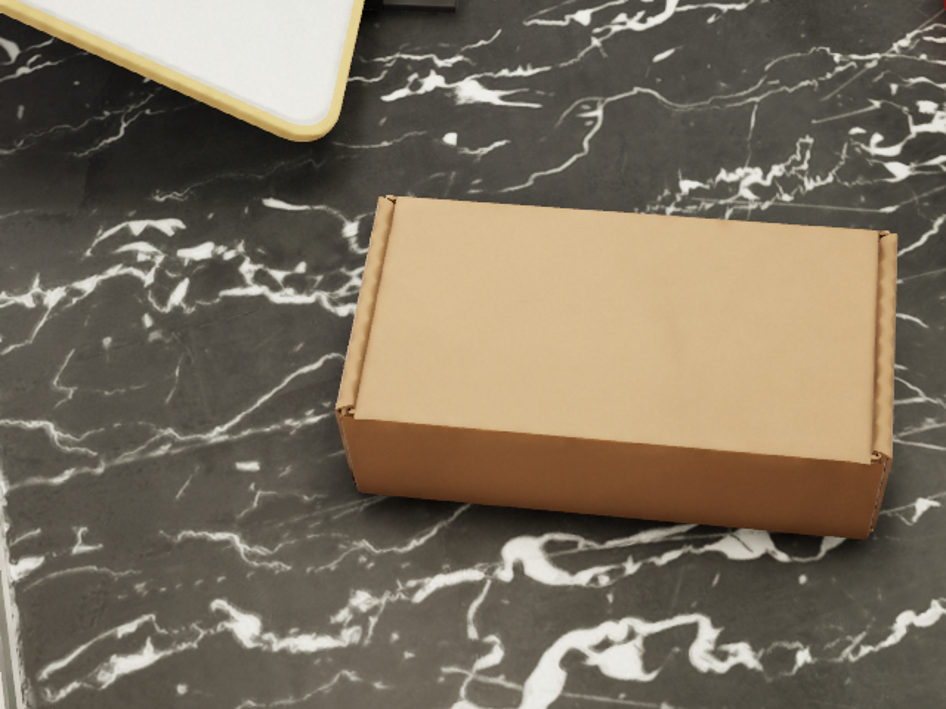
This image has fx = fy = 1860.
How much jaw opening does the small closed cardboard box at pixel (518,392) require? 107 mm
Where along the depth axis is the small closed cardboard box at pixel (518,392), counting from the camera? Roughly 625 mm.
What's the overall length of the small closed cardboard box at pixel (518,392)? About 185 mm.
